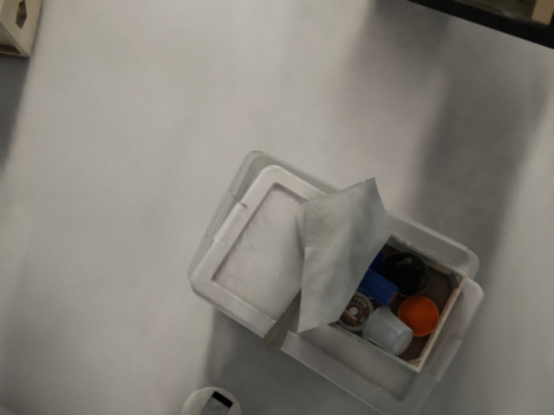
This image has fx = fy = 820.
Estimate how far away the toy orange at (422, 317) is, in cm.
98.0
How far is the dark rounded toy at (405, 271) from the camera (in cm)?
101.3
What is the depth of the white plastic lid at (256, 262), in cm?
107.9
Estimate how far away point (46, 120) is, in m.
1.21
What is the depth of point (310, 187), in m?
1.08
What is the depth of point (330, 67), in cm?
122.7
